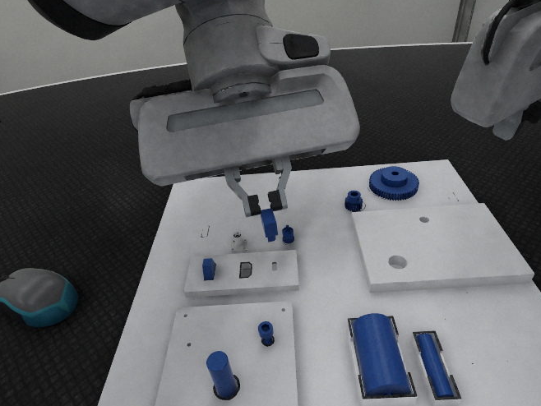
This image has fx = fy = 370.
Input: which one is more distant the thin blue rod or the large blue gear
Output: large blue gear
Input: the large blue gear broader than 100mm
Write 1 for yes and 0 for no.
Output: 0
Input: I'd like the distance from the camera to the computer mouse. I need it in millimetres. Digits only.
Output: 350
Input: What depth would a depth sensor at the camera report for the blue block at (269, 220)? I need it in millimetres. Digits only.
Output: 331
